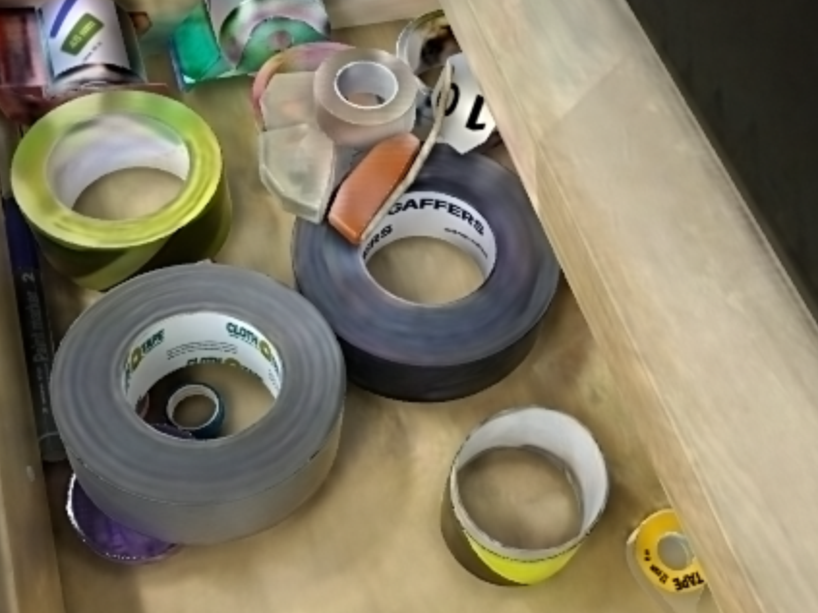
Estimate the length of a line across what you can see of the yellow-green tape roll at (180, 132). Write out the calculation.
Real size ≈ 11.1 cm
Edges: (25, 216), (222, 153)
Apparent size = √((222 − 25)² + (216 − 153)²) = 207 px
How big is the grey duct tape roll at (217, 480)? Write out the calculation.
Real size ≈ 13.7 cm
Edges: (50, 404), (344, 404)
Apparent size = 344 − 50 = 294 px
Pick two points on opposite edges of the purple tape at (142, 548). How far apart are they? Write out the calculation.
Real size ≈ 5.6 cm
Edges: (65, 501), (160, 560)
Apparent size = √((160 − 65)² + (560 − 501)²) = 112 px
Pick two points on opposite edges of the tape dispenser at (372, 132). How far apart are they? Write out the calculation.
Real size ≈ 9.0 cm
Edges: (319, 67), (413, 181)
Apparent size = √((413 − 319)² + (181 − 67)²) = 148 px
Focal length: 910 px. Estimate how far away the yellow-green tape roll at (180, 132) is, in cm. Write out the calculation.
Distance = focal length × real size ÷ apparent size = 910 × 11.1 ÷ 207 = 48.8 cm
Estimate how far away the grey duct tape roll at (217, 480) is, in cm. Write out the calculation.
Distance = focal length × real size ÷ apparent size = 910 × 13.7 ÷ 294 = 42.4 cm
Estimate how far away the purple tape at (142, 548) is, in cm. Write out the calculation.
Distance = focal length × real size ÷ apparent size = 910 × 5.6 ÷ 112 = 45.5 cm
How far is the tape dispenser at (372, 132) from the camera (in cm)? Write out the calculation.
Distance = focal length × real size ÷ apparent size = 910 × 9.0 ÷ 148 = 55.3 cm
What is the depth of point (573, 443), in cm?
49.0
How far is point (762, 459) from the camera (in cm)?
37.5
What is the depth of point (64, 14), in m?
0.55
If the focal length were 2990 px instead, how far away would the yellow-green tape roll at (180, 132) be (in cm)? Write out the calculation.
Distance = focal length × real size ÷ apparent size = 2990 × 11.1 ÷ 207 = 160.3 cm
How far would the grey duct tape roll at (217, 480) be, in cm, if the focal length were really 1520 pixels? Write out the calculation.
Distance = focal length × real size ÷ apparent size = 1520 × 13.7 ÷ 294 = 70.8 cm
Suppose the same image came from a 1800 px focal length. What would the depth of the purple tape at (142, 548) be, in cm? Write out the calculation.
Distance = focal length × real size ÷ apparent size = 1800 × 5.6 ÷ 112 = 90.0 cm
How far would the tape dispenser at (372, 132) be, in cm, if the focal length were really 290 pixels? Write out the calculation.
Distance = focal length × real size ÷ apparent size = 290 × 9.0 ÷ 148 = 17.6 cm
